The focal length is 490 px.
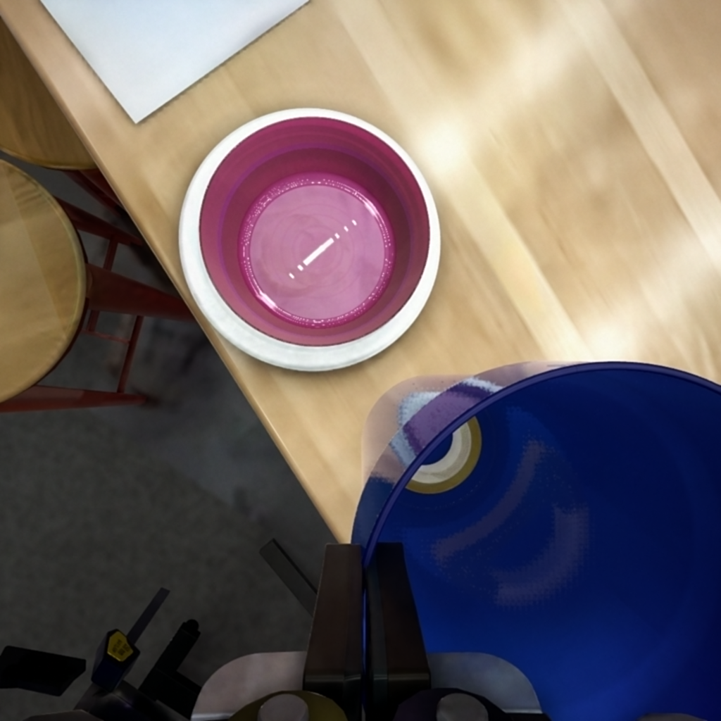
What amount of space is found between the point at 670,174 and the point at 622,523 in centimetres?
28.7

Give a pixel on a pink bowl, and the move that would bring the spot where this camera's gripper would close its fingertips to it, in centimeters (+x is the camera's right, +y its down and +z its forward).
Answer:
[300, 170], offset (-3.7, -15.7, 20.1)

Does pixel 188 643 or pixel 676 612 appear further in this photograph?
pixel 188 643

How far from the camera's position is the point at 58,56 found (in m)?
0.30

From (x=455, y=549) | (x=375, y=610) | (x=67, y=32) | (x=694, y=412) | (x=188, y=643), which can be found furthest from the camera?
(x=188, y=643)

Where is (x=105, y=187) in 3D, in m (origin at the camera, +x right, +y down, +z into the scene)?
(-0.349, -0.237, 0.665)

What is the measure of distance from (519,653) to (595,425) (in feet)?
0.22

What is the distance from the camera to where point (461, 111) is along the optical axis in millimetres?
316

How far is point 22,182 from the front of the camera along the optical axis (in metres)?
0.60

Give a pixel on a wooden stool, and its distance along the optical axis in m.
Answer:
[50, 282], 0.603 m

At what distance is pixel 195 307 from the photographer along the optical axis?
30.4 cm

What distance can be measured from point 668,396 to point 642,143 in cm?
30.1

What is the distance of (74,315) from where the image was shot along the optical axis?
1.988 ft

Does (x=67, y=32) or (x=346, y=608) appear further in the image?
(x=67, y=32)

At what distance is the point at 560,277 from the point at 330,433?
18.2cm

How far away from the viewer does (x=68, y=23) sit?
296 millimetres

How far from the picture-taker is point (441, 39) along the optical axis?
1.036ft

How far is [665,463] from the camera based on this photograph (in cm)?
11.7

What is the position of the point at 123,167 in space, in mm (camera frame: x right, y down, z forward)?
(-147, -119, 301)
